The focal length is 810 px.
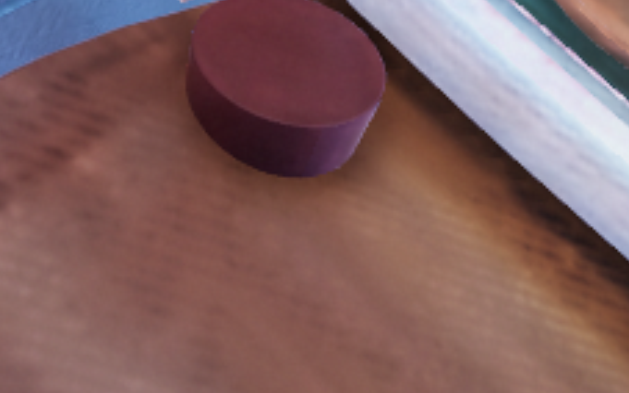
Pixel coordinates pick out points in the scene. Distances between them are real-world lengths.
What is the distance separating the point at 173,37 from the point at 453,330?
3.51 inches

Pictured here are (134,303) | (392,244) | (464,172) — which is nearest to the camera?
(134,303)

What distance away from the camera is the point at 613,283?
19.4 cm

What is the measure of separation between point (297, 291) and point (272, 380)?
19mm

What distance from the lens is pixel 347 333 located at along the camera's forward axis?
0.16 m

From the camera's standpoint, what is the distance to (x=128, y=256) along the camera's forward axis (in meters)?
0.15

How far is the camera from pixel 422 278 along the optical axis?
174 mm

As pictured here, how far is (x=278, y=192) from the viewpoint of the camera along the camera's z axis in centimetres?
17.2

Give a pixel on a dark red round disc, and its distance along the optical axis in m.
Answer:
(261, 112), 0.160 m

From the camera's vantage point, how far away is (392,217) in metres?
0.18

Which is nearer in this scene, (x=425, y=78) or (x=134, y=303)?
(x=134, y=303)

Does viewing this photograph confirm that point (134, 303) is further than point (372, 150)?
No

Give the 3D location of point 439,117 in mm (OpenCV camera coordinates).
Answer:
(32, -20, 203)

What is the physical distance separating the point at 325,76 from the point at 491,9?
0.05 metres

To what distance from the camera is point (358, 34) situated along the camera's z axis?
7.15 inches

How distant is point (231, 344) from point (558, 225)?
0.09 meters

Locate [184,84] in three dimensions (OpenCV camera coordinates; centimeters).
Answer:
(-2.8, -2.4, 17.8)

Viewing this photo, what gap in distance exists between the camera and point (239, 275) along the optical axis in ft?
0.52
